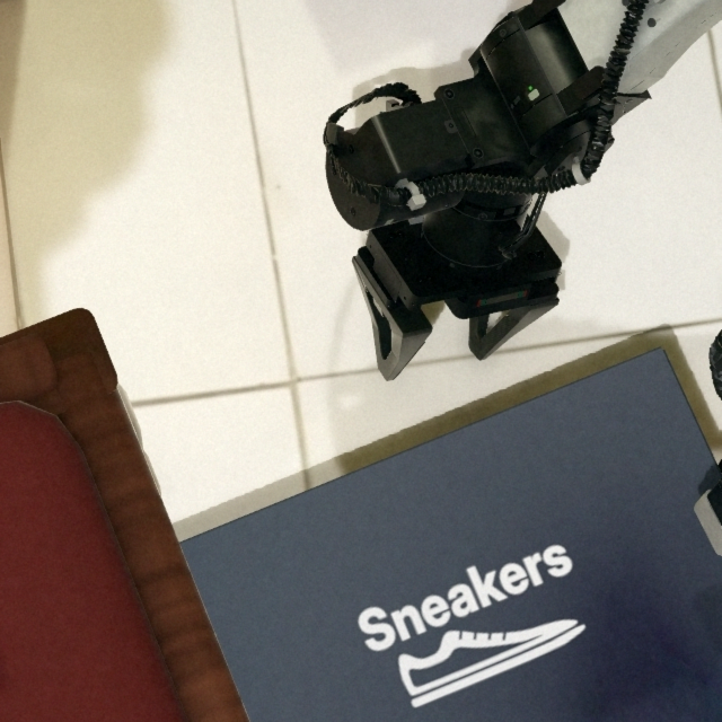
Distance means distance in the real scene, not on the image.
As the crow flies, point x=428, y=238 to point x=681, y=364 is 21 cm.
Taking depth into account, point x=714, y=565 and point x=478, y=426 are 16 cm apart.
The camera sees point x=153, y=140 at a depth of 179 cm.
Point x=608, y=212 appears at a camera distance of 177 cm.
The depth of point x=714, y=565 is 159 cm.
